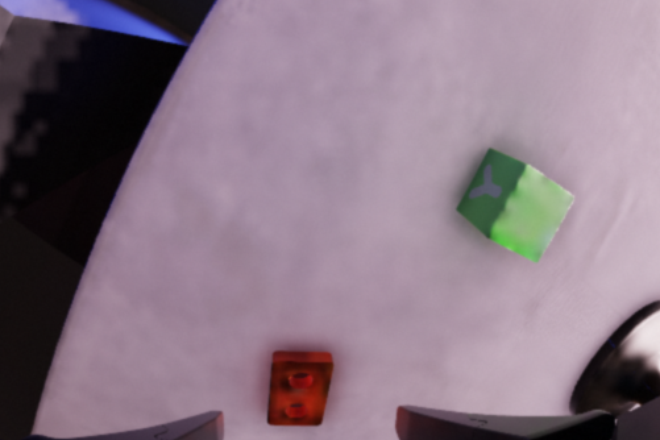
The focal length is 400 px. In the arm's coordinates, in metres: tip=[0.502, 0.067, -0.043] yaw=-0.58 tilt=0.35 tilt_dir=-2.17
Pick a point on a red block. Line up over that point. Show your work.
Red block: pixel (282, 382)
Spot straight below the gripper: (307, 368)
Gap right in the image ≈ -0.010 m
Gap up in the image ≈ -0.009 m
Image right, in the arm's axes = (cos(yaw), sin(yaw)) = (cos(-0.58), sin(-0.58)) = (0.836, -0.548)
Image up, in the arm's axes = (-sin(yaw), cos(yaw)) = (0.548, 0.836)
Move = gap right × image right + gap up × image up = -0.010 × (0.836, -0.548) + (-0.009) × (0.548, 0.836) = (-0.013, -0.002) m
New position = tip + move = (0.502, 0.067) + (-0.013, -0.002) = (0.489, 0.065) m
Distance to move = √((-0.013)² + (-0.002)²) = 0.013 m
Lined up before the move (within 0.02 m)? 0.013 < 0.02, so yes
